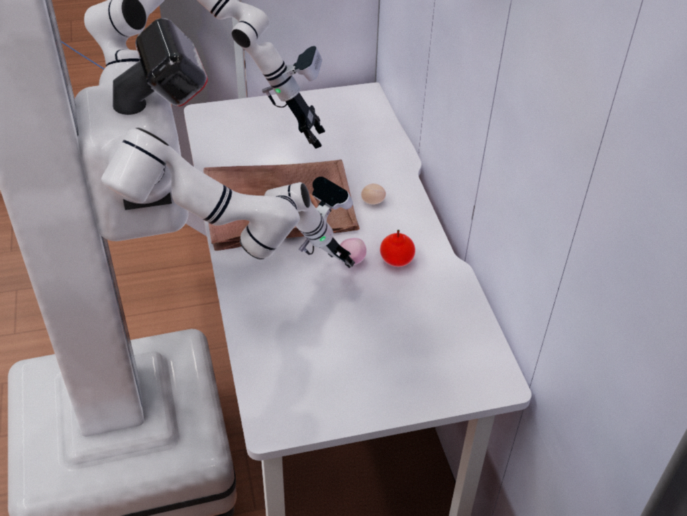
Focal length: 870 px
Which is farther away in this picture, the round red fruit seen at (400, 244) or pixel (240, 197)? The round red fruit seen at (400, 244)
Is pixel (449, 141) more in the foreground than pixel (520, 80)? No
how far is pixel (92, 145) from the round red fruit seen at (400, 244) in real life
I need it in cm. 76 cm
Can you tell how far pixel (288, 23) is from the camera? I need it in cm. 245 cm
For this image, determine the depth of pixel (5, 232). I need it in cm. 321 cm
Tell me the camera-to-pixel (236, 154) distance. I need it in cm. 238 cm
